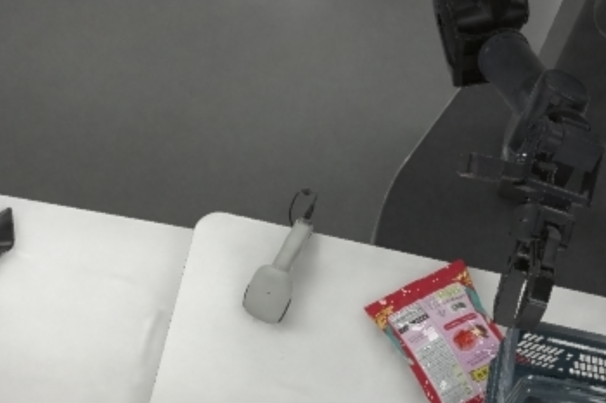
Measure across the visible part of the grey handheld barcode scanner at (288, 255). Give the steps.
Physical size ≈ 20.6 cm
Edges: (257, 318), (314, 204)
Apparent size = √((314 − 257)² + (318 − 204)²) = 127 px
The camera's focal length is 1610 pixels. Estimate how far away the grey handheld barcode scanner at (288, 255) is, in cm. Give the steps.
Depth = focal length × physical size ÷ apparent size = 1610 × 20.6 ÷ 127 = 261.1 cm
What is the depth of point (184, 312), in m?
2.42
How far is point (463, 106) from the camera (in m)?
3.18
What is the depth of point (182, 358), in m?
2.39
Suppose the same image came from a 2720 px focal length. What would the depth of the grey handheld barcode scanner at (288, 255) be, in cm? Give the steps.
Depth = focal length × physical size ÷ apparent size = 2720 × 20.6 ÷ 127 = 441.2 cm
